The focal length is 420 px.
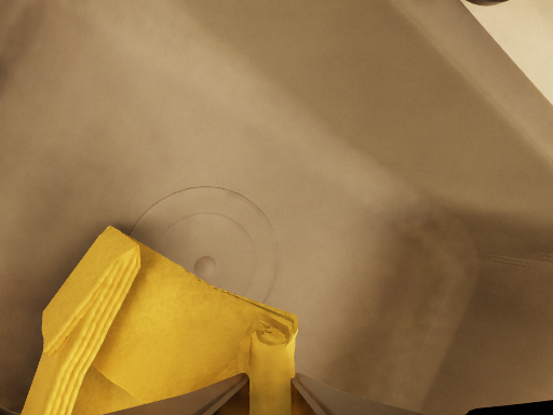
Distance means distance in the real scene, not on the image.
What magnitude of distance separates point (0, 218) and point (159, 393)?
0.234ft

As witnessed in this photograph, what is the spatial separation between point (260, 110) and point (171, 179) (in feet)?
0.13

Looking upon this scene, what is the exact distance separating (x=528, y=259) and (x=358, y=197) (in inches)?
2.78

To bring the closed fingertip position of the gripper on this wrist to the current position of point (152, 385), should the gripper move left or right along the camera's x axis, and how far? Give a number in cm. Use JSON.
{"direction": "left", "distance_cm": 2.9}

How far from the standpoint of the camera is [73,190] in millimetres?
131

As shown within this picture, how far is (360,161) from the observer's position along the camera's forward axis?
165 millimetres

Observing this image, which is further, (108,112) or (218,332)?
(108,112)

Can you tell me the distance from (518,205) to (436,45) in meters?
0.08

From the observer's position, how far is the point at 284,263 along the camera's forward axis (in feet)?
0.54

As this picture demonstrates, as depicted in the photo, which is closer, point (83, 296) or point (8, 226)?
point (83, 296)

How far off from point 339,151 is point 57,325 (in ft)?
0.36

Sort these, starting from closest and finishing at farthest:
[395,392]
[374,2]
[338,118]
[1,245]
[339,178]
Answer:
[374,2] → [1,245] → [338,118] → [339,178] → [395,392]

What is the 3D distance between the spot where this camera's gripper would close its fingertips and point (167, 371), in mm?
26

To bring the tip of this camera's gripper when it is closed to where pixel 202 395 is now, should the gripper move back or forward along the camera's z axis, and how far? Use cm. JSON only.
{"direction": "back", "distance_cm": 3.9}

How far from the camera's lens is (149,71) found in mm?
136

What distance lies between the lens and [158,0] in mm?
125

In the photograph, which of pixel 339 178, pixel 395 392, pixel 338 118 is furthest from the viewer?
pixel 395 392

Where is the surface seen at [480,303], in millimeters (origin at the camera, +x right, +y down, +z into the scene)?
(89, 42, 183)

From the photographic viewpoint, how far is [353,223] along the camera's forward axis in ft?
0.57

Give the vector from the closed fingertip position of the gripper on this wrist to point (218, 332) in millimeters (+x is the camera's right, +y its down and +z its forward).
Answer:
(-12, -11, 7)

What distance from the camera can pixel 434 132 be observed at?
0.417 ft

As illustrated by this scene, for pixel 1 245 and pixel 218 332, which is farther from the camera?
pixel 1 245

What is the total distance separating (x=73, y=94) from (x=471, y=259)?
0.17 meters

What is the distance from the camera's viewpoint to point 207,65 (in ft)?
0.46

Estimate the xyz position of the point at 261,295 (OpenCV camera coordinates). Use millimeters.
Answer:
(-6, 34, 161)

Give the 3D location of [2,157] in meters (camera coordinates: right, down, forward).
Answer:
(-0.080, -0.015, 0.122)

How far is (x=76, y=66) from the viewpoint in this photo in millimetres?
127
